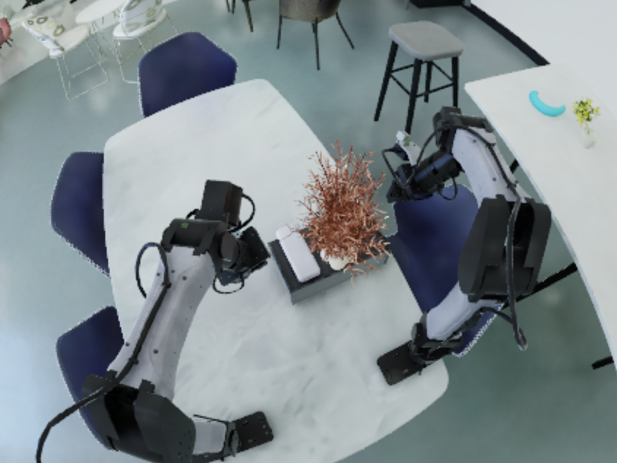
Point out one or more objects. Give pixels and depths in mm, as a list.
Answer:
- reddish-brown artificial plant [337,235]: 604 mm

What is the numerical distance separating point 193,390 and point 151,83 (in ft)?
3.941

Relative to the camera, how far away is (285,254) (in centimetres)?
76.4

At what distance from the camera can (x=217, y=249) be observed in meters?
0.425

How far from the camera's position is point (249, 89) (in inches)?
45.67

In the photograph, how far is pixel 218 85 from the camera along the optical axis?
1486 millimetres

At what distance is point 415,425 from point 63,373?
1279 mm

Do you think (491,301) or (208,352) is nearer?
(491,301)

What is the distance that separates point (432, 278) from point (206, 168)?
2.456 feet

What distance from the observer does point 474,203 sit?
799 millimetres

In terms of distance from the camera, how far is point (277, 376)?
2.304ft

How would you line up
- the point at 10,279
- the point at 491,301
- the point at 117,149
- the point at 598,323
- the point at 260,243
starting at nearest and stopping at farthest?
the point at 491,301 < the point at 260,243 < the point at 117,149 < the point at 598,323 < the point at 10,279

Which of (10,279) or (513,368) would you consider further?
(10,279)

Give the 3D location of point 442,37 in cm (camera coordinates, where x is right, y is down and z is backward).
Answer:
(68.2, -97.0, -147.8)

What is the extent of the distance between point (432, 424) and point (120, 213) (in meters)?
1.407

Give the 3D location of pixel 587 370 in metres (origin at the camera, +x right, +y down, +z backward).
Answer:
(1.423, 0.690, -1.278)

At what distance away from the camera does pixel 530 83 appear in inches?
45.23

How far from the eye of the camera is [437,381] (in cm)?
68.2
